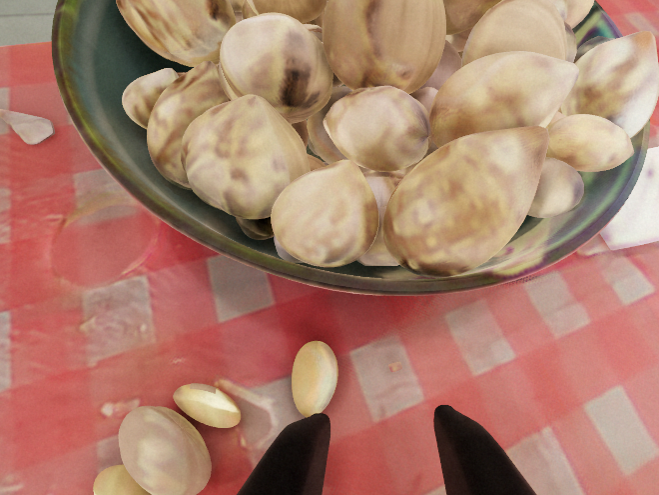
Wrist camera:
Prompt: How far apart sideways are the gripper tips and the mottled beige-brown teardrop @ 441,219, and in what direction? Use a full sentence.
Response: The side-to-side move that centers the gripper on the mottled beige-brown teardrop @ 441,219 is 17 mm right.

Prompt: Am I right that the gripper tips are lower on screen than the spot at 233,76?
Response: Yes.

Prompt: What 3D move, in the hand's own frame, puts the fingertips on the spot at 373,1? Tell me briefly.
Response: Go 3 mm left, 125 mm up and 32 mm forward.

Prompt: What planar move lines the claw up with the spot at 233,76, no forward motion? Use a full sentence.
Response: Pointing the fingers straight at the spot at 233,76 calls for a shift of 54 mm left and 104 mm up.

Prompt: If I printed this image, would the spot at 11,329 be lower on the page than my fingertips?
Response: No.

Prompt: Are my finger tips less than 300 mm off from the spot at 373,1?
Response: yes

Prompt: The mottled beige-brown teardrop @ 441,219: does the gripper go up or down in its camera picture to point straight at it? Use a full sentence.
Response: In the wrist camera image, pointing straight at the mottled beige-brown teardrop @ 441,219 requires the gripper to move up.

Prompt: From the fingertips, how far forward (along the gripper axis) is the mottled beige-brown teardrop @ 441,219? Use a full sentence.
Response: The axial distance from the jaws to the mottled beige-brown teardrop @ 441,219 is 6 mm.

